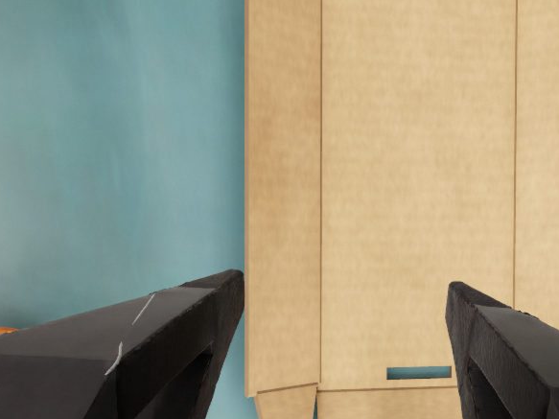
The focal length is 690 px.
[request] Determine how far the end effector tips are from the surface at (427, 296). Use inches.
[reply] 4 in, roughly.
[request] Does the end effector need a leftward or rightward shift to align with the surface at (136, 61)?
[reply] Should be left.
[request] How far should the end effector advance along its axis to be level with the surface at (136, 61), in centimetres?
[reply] I'd say 10 cm.
